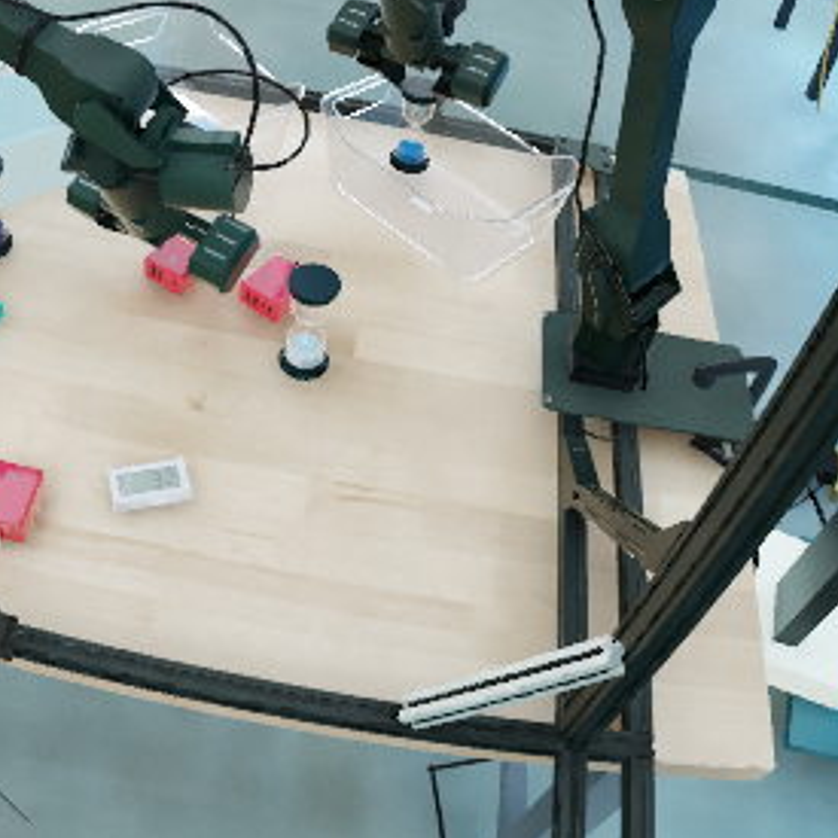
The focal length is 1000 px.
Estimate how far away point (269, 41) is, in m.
2.807
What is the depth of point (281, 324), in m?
0.938
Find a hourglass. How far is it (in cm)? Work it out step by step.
Position in the image: (415, 102)
Endpoints: (408, 173), (418, 76)
Apparent size = sqrt((418 - 408)**2 + (173 - 76)**2) = 98 px
Actual size ~ 11.1 cm
Distance = focal length * actual size / apparent size = 1000 * 11.1 / 98 = 113.3 cm
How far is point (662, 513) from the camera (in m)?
0.838
